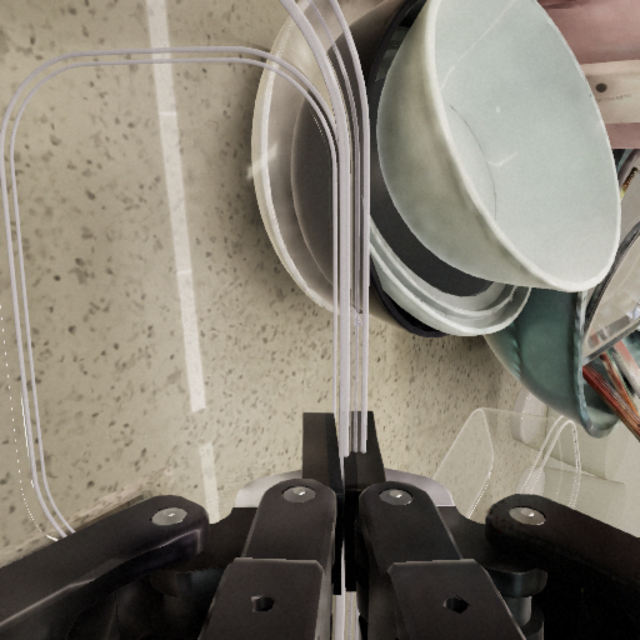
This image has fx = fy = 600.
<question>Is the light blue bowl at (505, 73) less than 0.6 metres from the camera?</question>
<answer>yes</answer>
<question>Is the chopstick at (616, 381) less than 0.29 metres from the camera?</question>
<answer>no</answer>
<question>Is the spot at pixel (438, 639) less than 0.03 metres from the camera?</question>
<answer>no</answer>
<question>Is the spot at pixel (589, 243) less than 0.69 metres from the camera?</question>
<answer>yes</answer>
